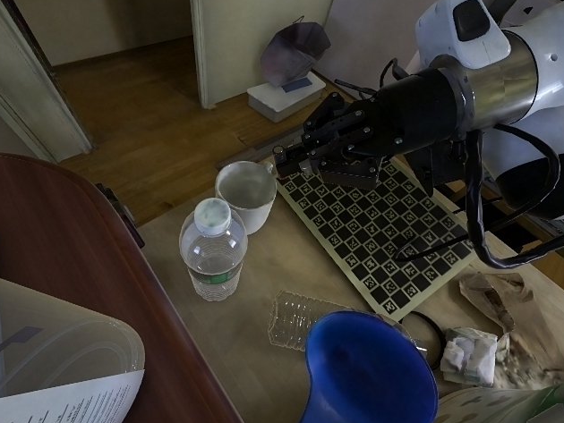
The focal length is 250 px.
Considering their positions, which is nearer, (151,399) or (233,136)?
(151,399)

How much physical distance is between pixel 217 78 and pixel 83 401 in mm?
1983

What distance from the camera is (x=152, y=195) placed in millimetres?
1383

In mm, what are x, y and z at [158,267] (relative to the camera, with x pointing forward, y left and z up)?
(342, 179, -79)

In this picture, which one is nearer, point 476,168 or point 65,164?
point 476,168

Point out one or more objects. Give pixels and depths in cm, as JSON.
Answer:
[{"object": "blue scoop", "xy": [352, 355], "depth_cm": 20.6}, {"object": "dark faceted container", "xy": [297, 50], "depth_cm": 154.6}, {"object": "storage box lid", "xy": [270, 99], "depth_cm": 183.8}, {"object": "standing water bottle", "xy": [209, 278], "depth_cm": 23.4}, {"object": "crumpled white packaging", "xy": [456, 362], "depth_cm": 32.9}]

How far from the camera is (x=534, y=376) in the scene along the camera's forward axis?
38.7 centimetres

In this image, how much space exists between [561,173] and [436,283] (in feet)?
0.640

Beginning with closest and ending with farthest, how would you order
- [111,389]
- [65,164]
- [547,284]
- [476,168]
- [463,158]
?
[111,389] → [476,168] → [463,158] → [547,284] → [65,164]

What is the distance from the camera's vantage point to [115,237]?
0.199 meters

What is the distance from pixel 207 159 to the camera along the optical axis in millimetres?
1596

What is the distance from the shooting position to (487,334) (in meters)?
0.368

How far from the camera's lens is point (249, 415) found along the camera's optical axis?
28.9cm

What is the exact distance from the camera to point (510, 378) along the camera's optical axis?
14.82 inches

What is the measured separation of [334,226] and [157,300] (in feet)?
0.980

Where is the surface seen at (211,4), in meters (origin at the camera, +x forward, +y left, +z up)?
(1.322, 0.407, 1.180)

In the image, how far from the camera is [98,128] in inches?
60.22

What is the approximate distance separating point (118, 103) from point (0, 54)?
2.659 feet
